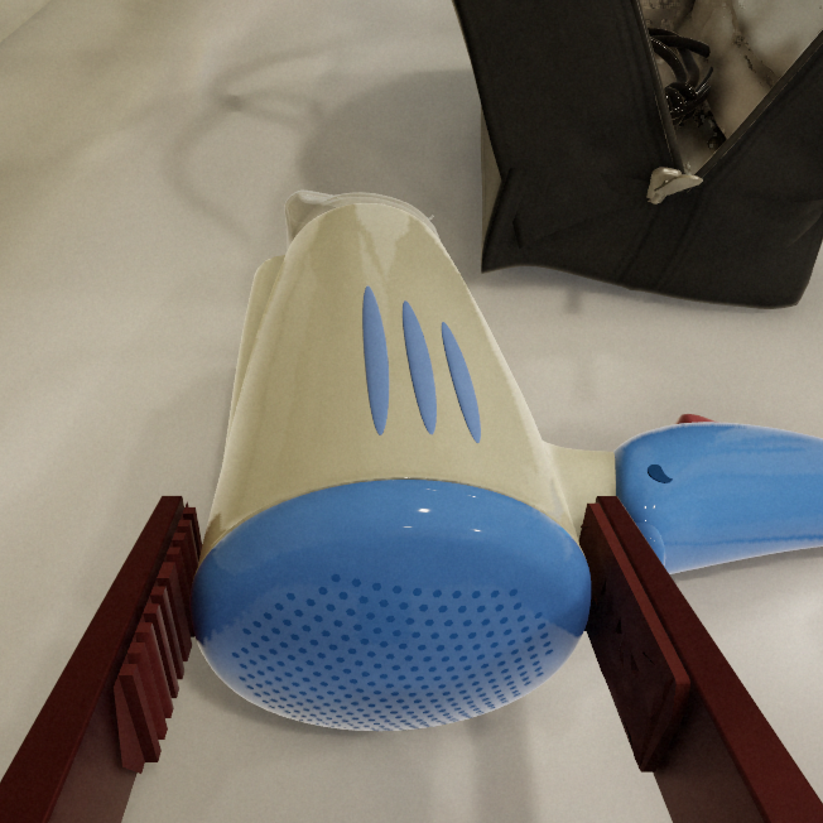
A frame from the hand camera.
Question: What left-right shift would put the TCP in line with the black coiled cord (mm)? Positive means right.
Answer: 143

